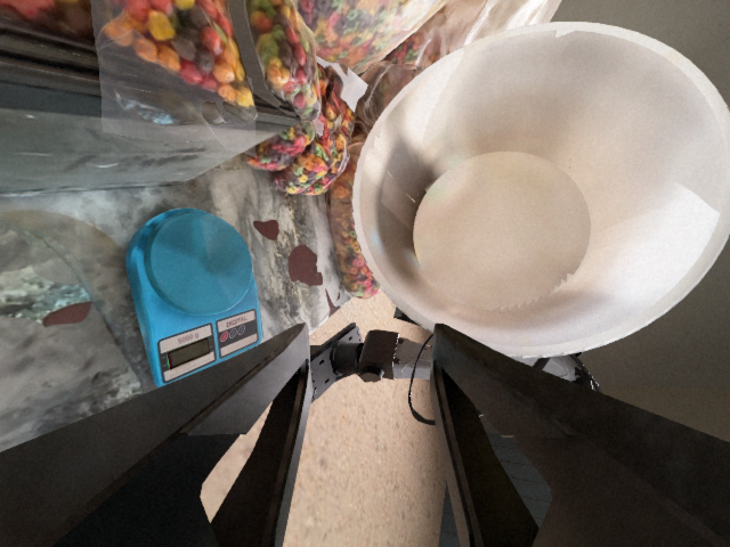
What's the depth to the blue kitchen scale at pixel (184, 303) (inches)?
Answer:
12.8 inches
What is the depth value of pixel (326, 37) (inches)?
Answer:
17.6 inches
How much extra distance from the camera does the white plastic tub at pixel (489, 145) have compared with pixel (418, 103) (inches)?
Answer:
1.5 inches
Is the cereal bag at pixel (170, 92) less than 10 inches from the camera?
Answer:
yes
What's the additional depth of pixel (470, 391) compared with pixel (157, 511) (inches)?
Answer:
1.1 inches
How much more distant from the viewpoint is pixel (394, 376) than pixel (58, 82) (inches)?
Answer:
15.2 inches
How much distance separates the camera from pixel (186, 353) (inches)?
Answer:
13.4 inches
